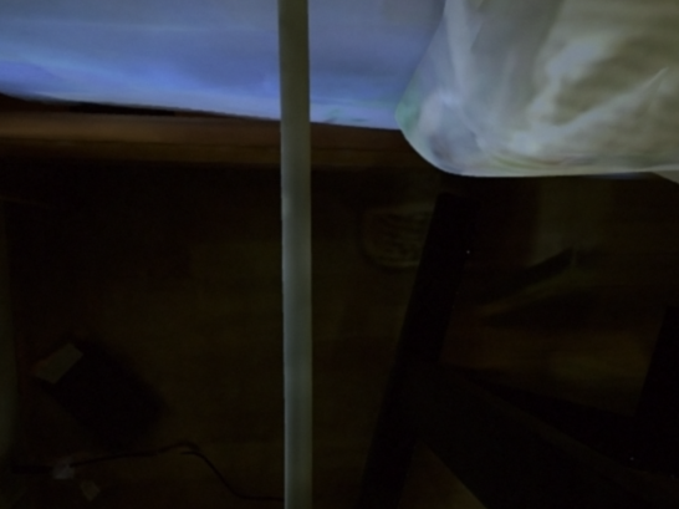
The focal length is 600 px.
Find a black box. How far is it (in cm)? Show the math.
Pixel: (112, 400)
Endpoints: (56, 354), (136, 434)
Apparent size = √((136 - 56)² + (434 - 354)²) = 113 px
Physical size ≈ 17.7 cm
Depth = focal length · physical size / apparent size = 600 · 17.7 / 113 = 94.0 cm
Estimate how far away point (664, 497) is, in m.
0.399
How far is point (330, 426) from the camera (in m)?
1.044
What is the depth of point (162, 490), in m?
1.021
